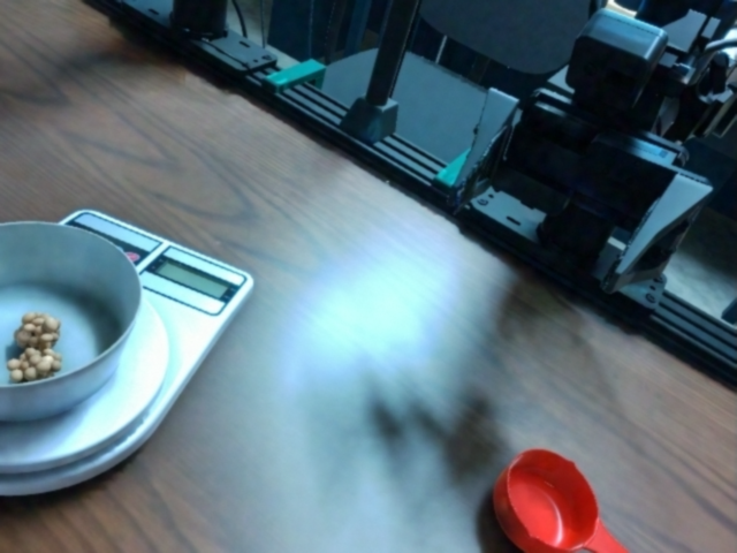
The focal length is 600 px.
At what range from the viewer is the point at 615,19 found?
31.8 cm

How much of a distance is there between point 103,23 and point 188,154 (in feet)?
0.923

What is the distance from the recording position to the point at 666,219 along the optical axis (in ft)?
1.068

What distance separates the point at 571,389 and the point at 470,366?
3.47 inches

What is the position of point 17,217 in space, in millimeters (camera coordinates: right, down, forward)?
(-278, -47, 478)

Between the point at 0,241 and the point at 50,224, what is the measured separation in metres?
0.029

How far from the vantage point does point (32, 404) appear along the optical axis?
12.11 inches

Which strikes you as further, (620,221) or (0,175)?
(0,175)

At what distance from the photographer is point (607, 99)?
0.344 metres

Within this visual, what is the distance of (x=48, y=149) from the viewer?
21.48 inches

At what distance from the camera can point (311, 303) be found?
1.612 ft

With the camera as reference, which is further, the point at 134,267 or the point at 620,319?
the point at 620,319

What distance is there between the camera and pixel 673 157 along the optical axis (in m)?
0.351

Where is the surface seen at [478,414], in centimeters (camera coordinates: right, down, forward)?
(8.3, 10.3, 45.4)

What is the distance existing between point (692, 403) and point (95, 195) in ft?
1.789

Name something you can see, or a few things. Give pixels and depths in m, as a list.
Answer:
- red measuring scoop (555, 523): 0.401 m

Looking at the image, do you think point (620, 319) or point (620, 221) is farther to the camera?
point (620, 319)

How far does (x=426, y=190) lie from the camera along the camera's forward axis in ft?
2.069
